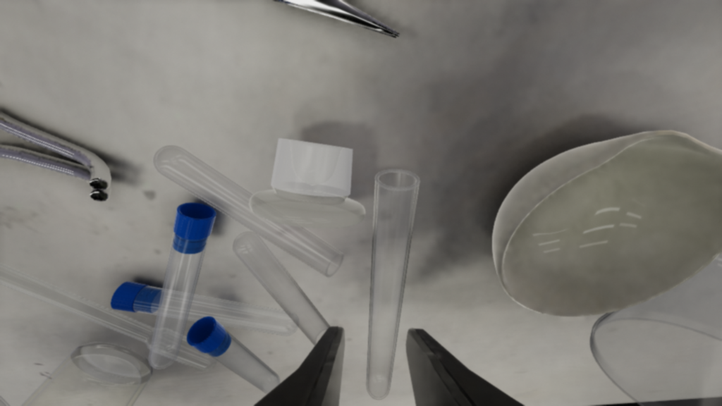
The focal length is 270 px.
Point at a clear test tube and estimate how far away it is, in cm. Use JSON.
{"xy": [304, 240], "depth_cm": 10.3}
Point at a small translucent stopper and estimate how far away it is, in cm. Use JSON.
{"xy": [314, 200], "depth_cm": 7.4}
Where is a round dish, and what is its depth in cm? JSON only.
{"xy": [662, 217], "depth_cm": 8.9}
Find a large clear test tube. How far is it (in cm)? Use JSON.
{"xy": [396, 208], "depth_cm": 8.8}
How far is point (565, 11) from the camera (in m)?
0.07
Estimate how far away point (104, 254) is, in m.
0.12
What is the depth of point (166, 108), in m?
0.09
